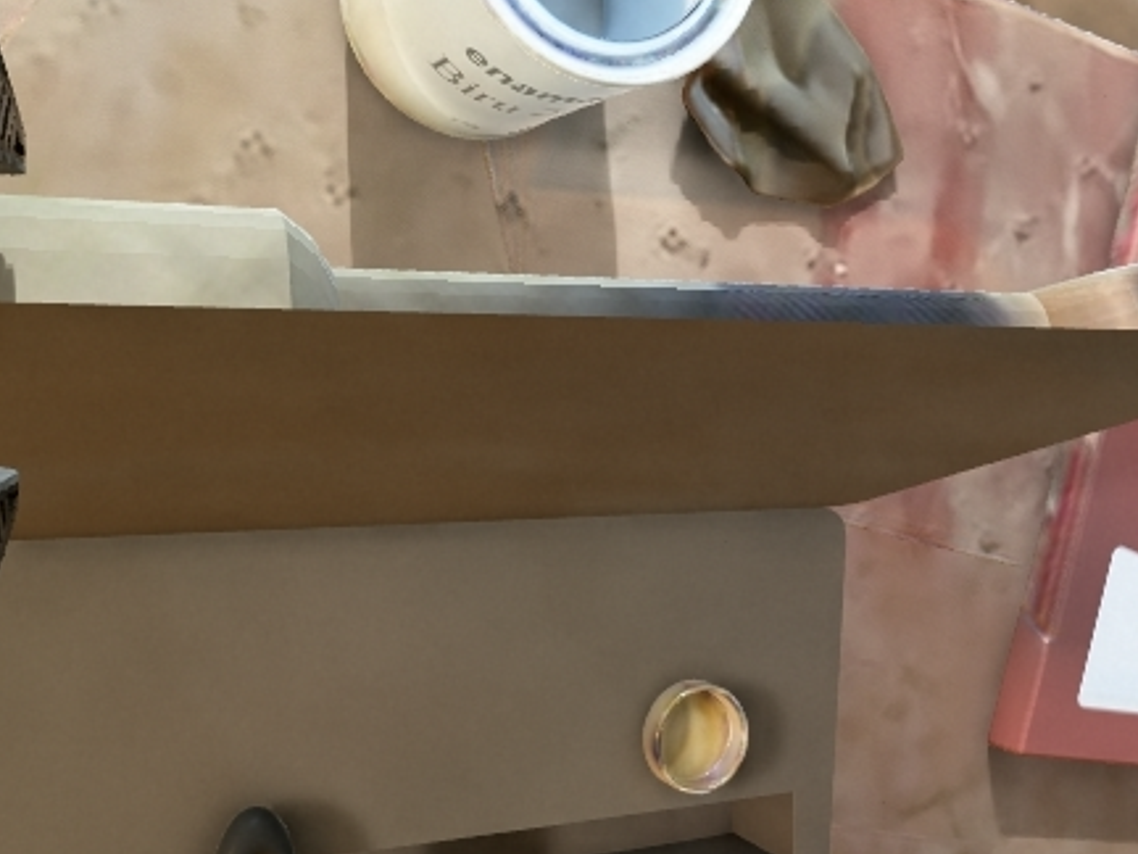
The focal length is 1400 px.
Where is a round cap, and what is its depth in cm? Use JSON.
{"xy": [709, 749], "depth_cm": 50.8}
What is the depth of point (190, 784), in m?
0.434
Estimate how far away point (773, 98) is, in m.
0.584
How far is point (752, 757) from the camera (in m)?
0.518
